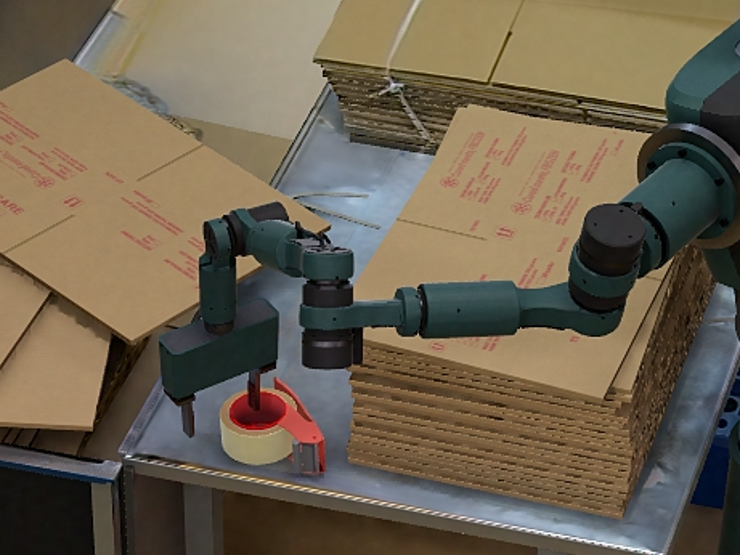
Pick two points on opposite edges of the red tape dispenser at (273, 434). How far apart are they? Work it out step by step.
Real span: about 11.9 cm
Endpoints: (226, 453), (312, 419)
Span in the image = sqrt((312 - 226)^2 + (453 - 419)^2) = 92 px
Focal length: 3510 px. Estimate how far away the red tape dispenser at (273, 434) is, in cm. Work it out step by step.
Distance from the camera = focal length * real span / span in the image = 3510 * 11.9 / 92 = 454.0 cm
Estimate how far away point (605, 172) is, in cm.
470.9
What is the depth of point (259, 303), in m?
4.44
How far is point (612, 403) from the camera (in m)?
4.37
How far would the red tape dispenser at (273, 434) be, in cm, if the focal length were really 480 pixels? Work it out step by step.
Distance from the camera = focal length * real span / span in the image = 480 * 11.9 / 92 = 62.1 cm
